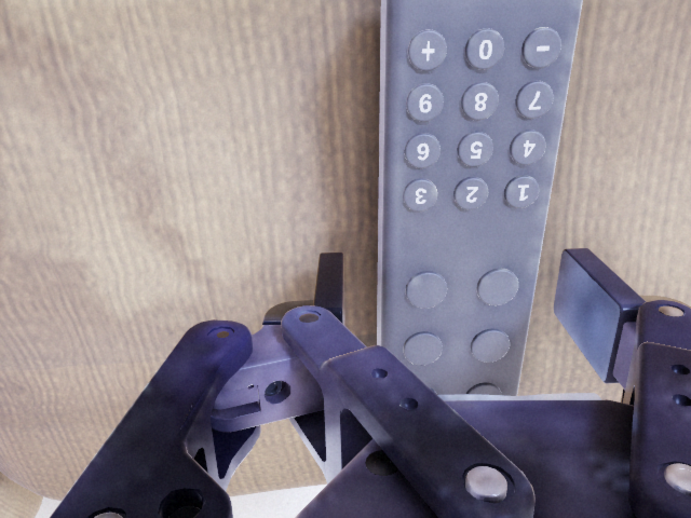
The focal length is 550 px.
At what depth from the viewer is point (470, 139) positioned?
0.133 m

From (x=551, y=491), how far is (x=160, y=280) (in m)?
0.135

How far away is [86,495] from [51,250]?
11.9 cm

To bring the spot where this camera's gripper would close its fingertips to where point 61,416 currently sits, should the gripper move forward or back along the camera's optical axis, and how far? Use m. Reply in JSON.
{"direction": "forward", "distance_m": 0.035}

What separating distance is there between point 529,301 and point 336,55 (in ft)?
0.287

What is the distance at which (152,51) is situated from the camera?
0.486ft

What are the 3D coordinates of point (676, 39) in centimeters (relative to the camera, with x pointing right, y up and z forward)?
(9.2, 6.1, 15.3)

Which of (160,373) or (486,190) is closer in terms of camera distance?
(160,373)

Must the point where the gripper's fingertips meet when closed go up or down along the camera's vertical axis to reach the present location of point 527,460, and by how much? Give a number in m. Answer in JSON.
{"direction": "down", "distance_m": 0.026}

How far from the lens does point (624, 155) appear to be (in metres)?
0.167

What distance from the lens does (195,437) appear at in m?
0.091

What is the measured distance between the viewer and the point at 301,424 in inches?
4.77

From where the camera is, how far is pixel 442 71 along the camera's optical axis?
0.126 m

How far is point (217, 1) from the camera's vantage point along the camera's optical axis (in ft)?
0.469

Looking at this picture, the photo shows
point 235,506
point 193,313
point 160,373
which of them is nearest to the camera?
point 160,373

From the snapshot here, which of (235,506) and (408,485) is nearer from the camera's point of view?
(408,485)

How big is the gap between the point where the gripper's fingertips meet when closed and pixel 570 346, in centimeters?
5.9

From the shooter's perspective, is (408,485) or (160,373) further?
(160,373)

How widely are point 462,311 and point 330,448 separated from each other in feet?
0.219

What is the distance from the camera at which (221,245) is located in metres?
0.172

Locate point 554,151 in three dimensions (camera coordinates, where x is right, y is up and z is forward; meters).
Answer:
(0.052, 0.027, 0.137)

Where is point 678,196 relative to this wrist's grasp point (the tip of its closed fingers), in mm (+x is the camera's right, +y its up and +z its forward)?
(72, 23, 2)

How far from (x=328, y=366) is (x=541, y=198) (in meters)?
0.078

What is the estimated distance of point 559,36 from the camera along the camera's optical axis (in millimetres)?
124

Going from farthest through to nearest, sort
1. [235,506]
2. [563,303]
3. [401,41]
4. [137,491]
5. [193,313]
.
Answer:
[235,506] > [193,313] > [563,303] > [401,41] > [137,491]

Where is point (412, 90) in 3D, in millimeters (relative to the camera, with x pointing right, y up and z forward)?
(16, 39, 127)

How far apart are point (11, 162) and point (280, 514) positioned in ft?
0.973
